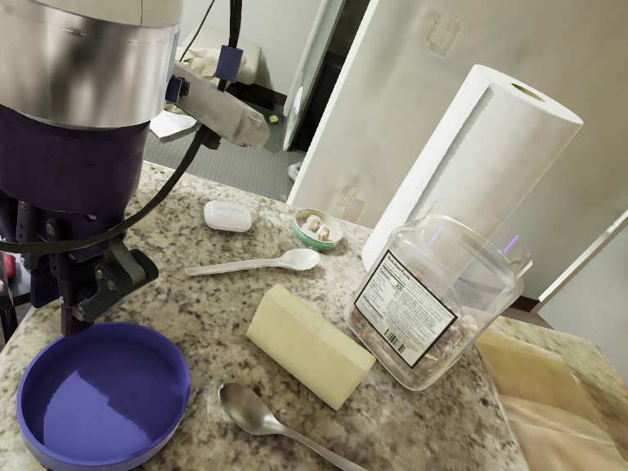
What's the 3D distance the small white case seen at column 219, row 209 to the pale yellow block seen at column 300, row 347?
around 22.3cm
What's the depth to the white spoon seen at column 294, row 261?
around 53.5cm
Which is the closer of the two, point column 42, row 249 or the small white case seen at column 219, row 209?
point column 42, row 249
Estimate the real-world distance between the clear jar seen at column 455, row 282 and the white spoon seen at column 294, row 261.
around 21.9cm
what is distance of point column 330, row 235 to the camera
around 61.3cm
